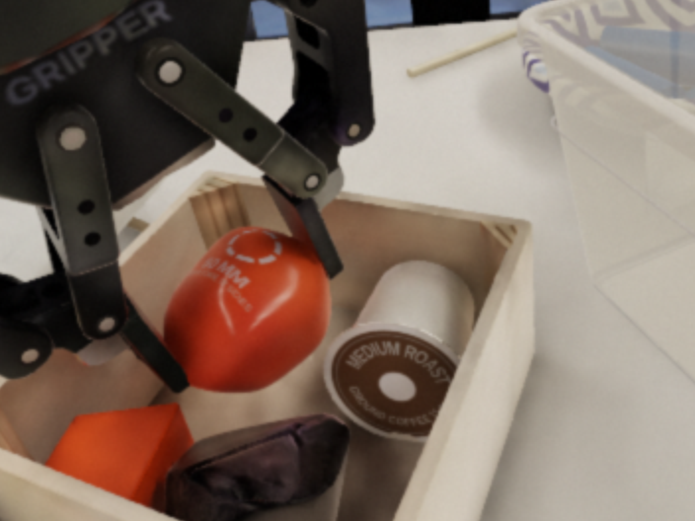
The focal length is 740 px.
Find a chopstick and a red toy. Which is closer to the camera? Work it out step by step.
Chopstick: pixel (437, 60), depth ≈ 47.4 cm
Red toy: pixel (247, 318), depth ≈ 21.0 cm
Compare the depths: 21.0 < 47.4
Closer to the camera: red toy
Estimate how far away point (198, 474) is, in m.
0.195
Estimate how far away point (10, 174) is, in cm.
15.9
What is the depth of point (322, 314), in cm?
22.7
